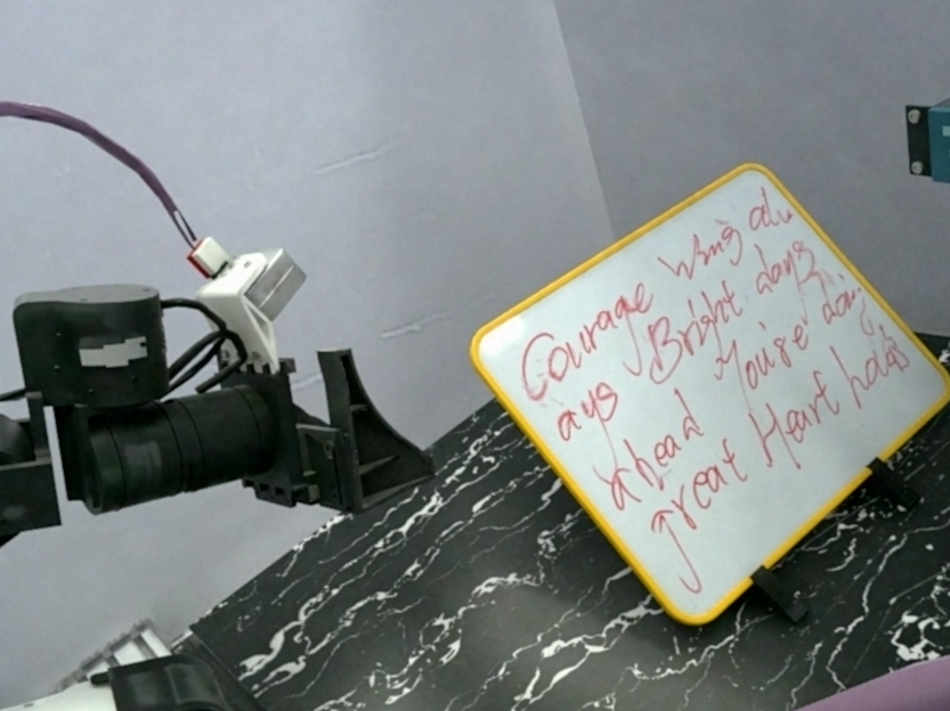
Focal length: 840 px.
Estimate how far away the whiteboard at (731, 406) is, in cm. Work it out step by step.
Physical span ~ 27.3 cm
Edges: (598, 255), (826, 514)
Span in pixels = sqrt((826 - 598)**2 + (514 - 255)**2) = 345 px
Distance = focal length * physical span / span in pixels = 840 * 27.3 / 345 = 66.5 cm
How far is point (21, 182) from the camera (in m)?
0.71
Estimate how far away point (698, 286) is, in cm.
70.1
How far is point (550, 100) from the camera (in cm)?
102.1
